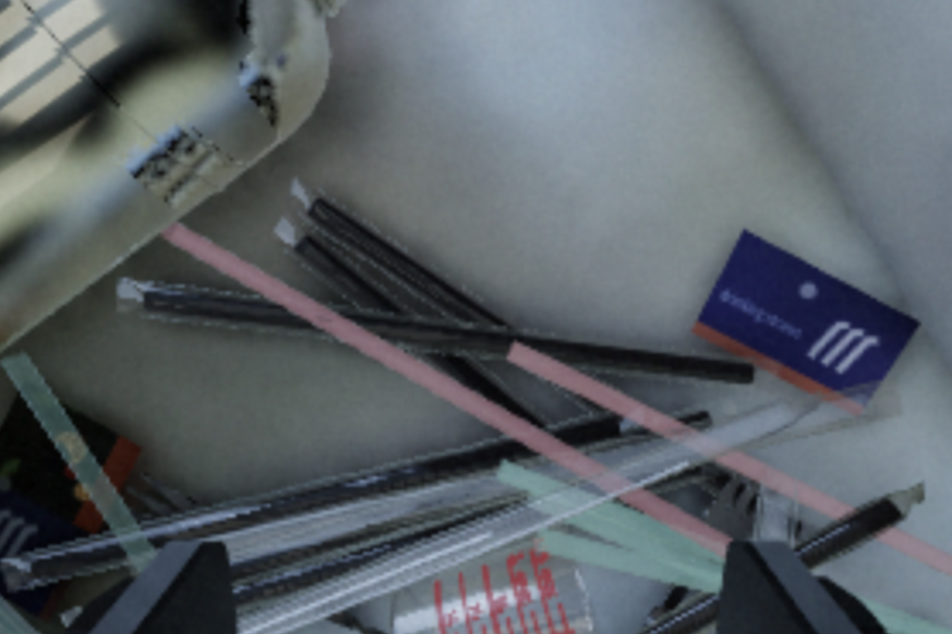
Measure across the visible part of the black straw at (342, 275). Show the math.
Physical span ≈ 4.2 cm
Edges: (277, 225), (389, 311)
Apparent span = √((389 − 277)² + (311 − 225)²) = 141 px
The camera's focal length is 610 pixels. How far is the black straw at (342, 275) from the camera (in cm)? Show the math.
Depth = focal length × physical span ÷ apparent span = 610 × 4.2 ÷ 141 = 18.2 cm
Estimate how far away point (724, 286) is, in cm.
18.7
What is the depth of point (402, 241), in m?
0.19
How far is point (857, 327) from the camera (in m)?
0.19
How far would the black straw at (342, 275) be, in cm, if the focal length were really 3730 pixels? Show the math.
Depth = focal length × physical span ÷ apparent span = 3730 × 4.2 ÷ 141 = 111.1 cm
